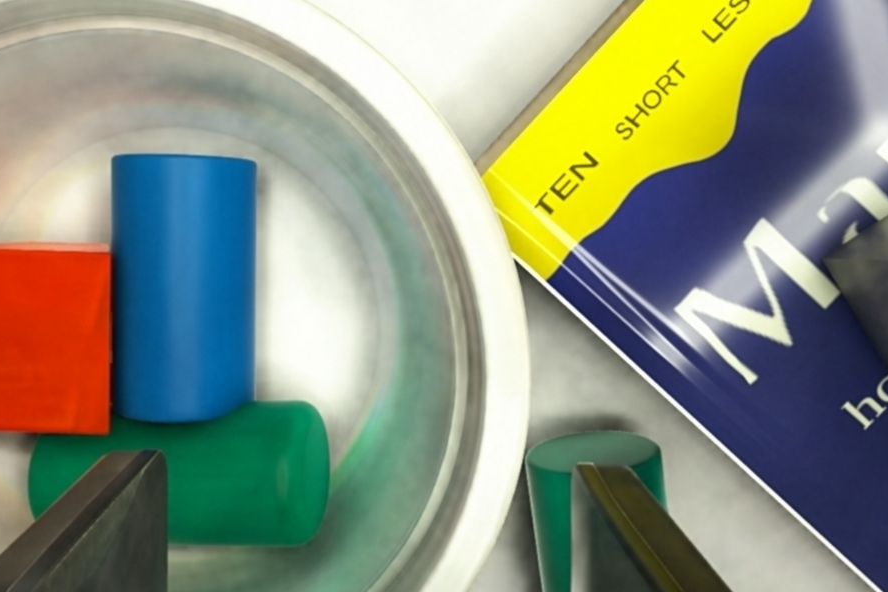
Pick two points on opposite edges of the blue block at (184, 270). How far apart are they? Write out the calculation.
Actual span ~ 5.7 cm
Opposite edges: (184, 154), (184, 421)
Span in pixels = 421 - 154 = 267 px
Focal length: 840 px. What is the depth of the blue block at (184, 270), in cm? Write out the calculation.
Depth = focal length * actual span / span in pixels = 840 * 5.7 / 267 = 17.9 cm
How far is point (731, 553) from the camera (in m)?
0.214
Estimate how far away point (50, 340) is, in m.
0.179
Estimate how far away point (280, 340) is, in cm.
21.0
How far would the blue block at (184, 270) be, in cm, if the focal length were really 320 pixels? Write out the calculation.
Depth = focal length * actual span / span in pixels = 320 * 5.7 / 267 = 6.8 cm
